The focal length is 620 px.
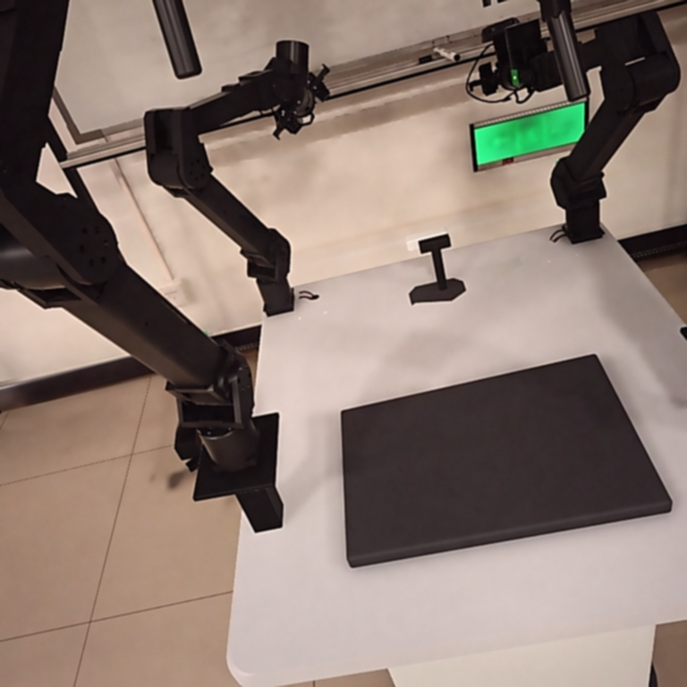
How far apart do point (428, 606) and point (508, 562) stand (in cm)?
10.6

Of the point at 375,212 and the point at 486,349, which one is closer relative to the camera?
the point at 486,349

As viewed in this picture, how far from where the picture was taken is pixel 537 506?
73.8 cm

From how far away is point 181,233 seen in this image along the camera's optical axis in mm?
2122

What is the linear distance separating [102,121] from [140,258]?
65.7 centimetres

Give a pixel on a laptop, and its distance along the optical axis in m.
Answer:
(549, 453), 0.793 m

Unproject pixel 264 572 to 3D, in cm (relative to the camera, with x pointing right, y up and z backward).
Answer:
(-10.0, -29.0, -79.1)

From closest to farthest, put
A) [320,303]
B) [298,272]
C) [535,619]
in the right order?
1. [535,619]
2. [320,303]
3. [298,272]

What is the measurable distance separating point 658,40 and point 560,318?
16.57 inches

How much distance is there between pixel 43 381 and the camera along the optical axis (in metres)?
2.445

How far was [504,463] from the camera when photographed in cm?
79.7

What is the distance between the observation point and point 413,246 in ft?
3.725

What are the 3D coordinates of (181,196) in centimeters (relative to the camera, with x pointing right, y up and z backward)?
(-26.5, 24.0, -102.0)

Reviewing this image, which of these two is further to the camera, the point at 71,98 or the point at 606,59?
the point at 71,98

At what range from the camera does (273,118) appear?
6.277ft

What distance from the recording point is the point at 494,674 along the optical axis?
0.988m

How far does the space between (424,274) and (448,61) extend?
597mm

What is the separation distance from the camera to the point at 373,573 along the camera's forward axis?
0.750 metres
